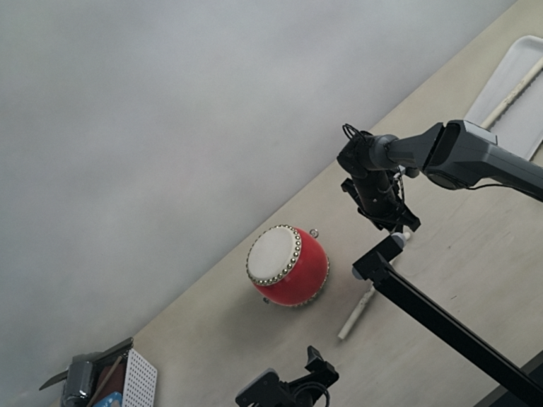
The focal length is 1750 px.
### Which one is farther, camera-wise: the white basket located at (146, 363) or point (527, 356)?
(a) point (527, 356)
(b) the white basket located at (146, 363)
b

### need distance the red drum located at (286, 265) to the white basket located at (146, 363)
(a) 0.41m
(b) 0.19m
a

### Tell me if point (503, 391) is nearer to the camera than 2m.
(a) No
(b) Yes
a

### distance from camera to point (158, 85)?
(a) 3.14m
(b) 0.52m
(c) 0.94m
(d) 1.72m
a

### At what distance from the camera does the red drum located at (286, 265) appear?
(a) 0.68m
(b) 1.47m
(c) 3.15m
c

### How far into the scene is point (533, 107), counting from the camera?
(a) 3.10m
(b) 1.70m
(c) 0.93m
a

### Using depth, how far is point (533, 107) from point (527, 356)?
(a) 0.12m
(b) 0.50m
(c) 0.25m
b

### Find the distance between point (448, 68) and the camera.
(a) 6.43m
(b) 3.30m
b

